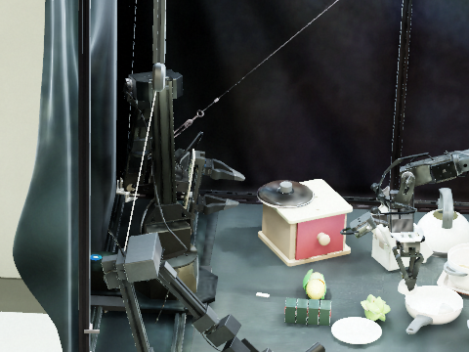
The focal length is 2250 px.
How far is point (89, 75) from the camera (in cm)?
400.1
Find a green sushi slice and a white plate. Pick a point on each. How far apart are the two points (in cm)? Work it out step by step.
Green sushi slice: pixel (300, 318), depth ≈ 449.2 cm
White plate: pixel (368, 334), depth ≈ 446.7 cm
Difference in the image plane ≈ 13.9 cm
Depth difference = 449.2 - 446.7 = 2.5 cm
Distance = sqrt(difference in the image plane^2 + depth difference^2) = sqrt(13.9^2 + 2.5^2) = 14.1 cm
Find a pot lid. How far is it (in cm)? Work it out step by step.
Position in the image: (274, 193)
Edges: (257, 194), (314, 194)
Size in pixels = 314 - 257 = 57 px
Real size ≈ 12.1 cm
Depth = focal length * real size / size in pixels = 2250 * 12.1 / 57 = 477.6 cm
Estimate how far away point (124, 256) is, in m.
3.93
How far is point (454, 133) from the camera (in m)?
4.89
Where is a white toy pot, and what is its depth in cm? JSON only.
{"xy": [464, 282], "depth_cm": 462.6}
